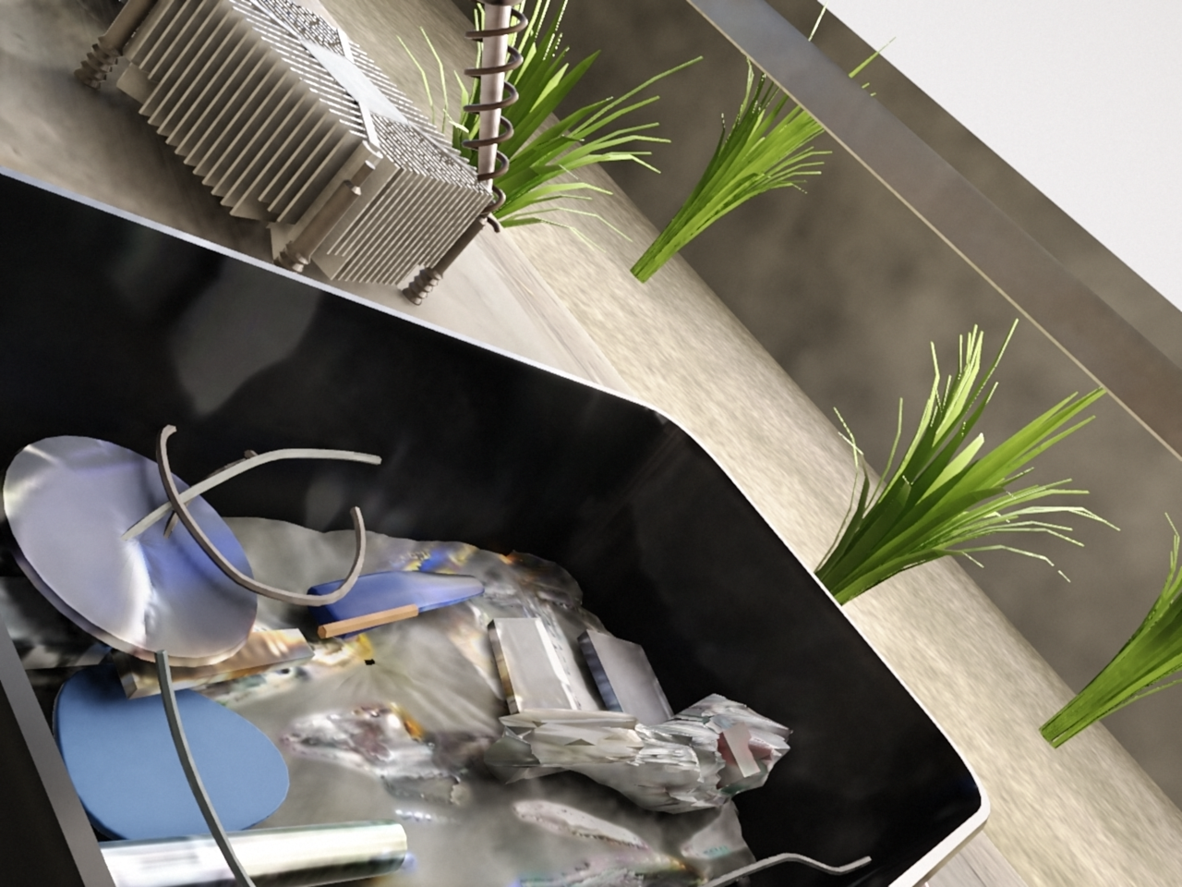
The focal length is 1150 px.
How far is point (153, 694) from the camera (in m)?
0.14
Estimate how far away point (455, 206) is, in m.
0.32
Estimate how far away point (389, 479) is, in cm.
20.4
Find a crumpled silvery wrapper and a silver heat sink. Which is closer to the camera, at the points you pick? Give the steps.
Crumpled silvery wrapper: pixel (704, 771), depth: about 20.4 cm
Silver heat sink: pixel (363, 161), depth: about 27.3 cm
Compare the depths: 20.4 < 27.3
Closer to the camera: crumpled silvery wrapper
